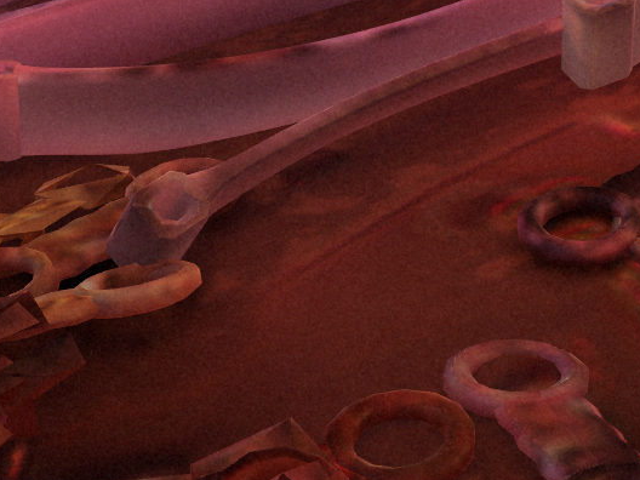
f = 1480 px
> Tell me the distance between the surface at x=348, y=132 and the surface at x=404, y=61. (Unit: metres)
roughly 0.025 m
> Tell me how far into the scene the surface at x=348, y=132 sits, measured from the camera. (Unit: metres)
0.271 m or so.
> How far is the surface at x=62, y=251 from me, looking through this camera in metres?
Looks like 0.249 m.
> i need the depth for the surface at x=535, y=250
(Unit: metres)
Around 0.235 m.
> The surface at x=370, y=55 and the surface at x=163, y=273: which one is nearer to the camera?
The surface at x=163, y=273, by the look of it.
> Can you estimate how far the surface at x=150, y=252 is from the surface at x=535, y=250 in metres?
Roughly 0.061 m in a straight line.
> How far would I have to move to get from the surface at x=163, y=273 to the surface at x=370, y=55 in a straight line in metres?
About 0.071 m.
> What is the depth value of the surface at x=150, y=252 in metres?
It's 0.236 m away.
